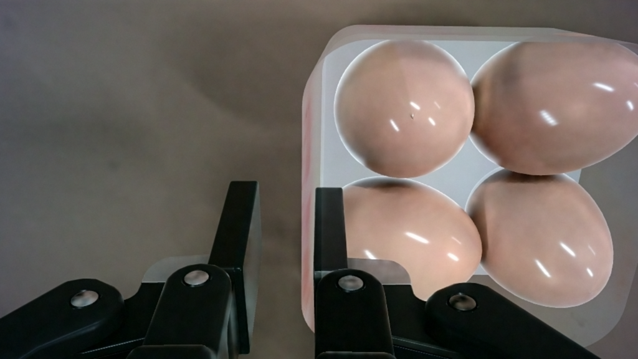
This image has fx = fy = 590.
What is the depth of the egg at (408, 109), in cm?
15.5
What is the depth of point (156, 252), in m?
0.226
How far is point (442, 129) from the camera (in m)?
0.144
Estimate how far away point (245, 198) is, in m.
0.135
